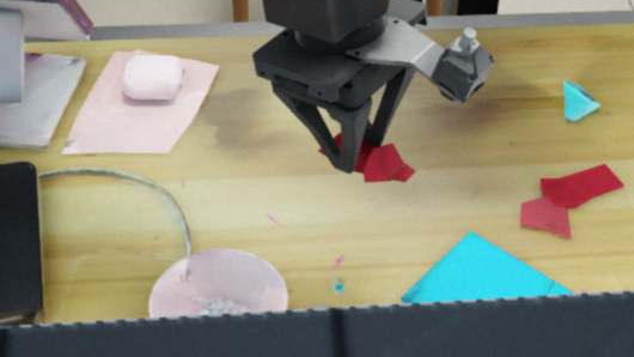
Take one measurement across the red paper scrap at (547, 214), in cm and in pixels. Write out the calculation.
Real size ≈ 3.9 cm
Edge pixels: (520, 207), (569, 221)
Size in the image = √((569 - 520)² + (221 - 207)²) = 51 px
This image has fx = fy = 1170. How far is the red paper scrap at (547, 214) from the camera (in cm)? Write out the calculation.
Distance from the camera = focal length × real size / size in the image = 1170 × 3.9 / 51 = 89.5 cm
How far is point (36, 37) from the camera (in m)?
1.04
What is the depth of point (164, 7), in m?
2.33
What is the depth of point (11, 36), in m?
0.94
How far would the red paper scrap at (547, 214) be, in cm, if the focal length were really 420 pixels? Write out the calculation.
Distance from the camera = focal length × real size / size in the image = 420 × 3.9 / 51 = 32.1 cm
